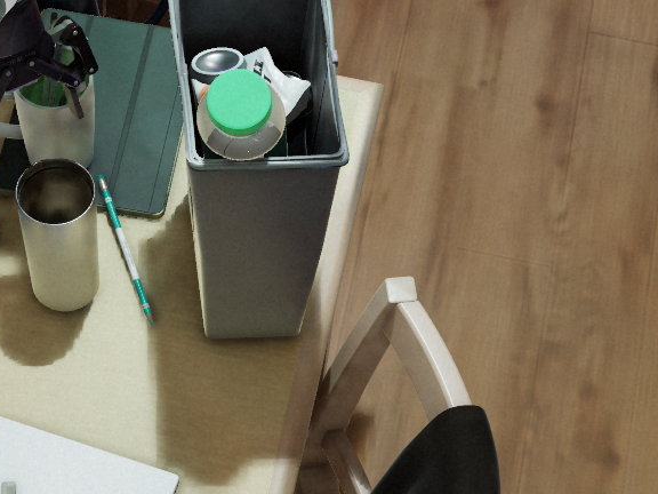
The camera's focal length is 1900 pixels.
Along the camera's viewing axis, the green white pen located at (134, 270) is 207 centimetres out.
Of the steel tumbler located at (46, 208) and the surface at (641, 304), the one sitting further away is the surface at (641, 304).
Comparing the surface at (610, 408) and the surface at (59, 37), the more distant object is the surface at (610, 408).
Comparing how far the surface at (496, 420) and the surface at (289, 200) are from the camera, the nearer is the surface at (289, 200).
